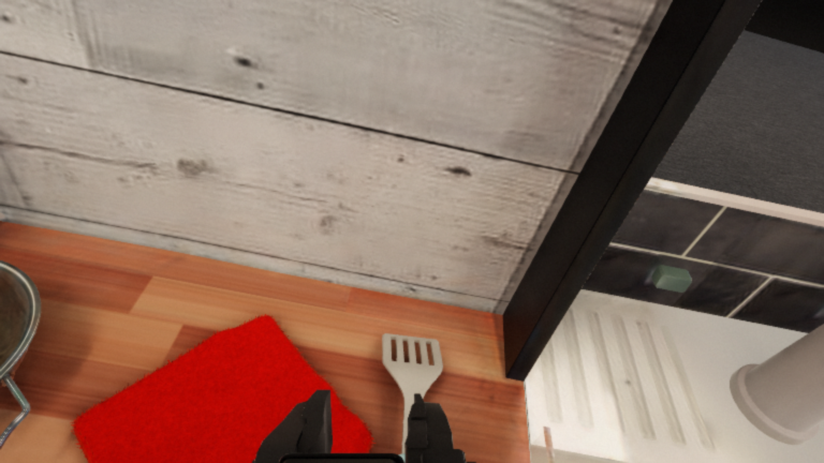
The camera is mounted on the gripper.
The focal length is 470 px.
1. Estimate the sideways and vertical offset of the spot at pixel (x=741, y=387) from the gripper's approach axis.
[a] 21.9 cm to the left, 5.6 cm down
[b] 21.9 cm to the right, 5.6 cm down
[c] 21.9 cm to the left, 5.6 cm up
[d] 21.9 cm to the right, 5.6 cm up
b
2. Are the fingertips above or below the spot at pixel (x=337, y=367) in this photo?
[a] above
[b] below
b
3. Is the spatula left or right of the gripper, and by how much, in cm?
1.3 cm to the right
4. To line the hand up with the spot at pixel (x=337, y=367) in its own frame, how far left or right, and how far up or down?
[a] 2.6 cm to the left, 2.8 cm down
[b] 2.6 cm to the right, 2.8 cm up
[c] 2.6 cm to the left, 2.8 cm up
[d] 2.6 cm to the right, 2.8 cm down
a
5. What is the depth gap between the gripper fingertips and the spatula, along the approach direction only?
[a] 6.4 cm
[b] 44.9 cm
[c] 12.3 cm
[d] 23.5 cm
a
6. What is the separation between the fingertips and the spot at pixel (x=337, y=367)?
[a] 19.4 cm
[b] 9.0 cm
b
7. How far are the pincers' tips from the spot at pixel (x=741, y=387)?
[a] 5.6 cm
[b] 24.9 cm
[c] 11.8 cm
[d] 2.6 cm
b
